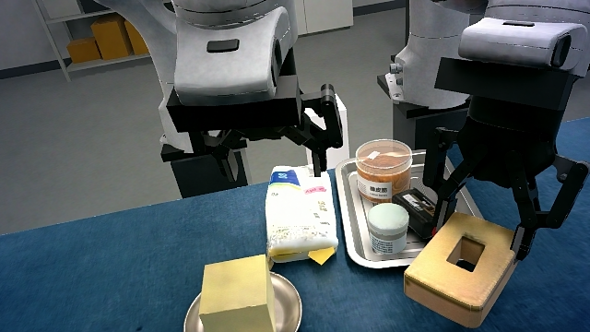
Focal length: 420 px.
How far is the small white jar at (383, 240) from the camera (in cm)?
53.7
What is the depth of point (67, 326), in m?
0.524
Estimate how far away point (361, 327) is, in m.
0.470
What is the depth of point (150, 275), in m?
0.580
